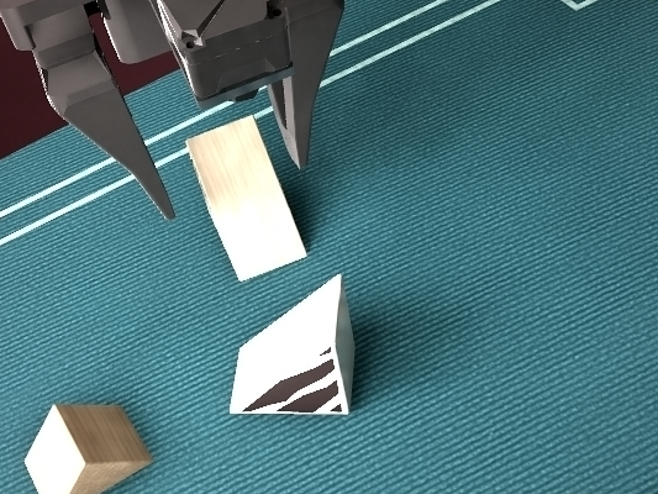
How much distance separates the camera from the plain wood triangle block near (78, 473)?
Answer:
0.306 meters
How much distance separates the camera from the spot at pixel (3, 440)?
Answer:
0.336 meters
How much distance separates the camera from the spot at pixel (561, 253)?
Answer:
0.358 meters
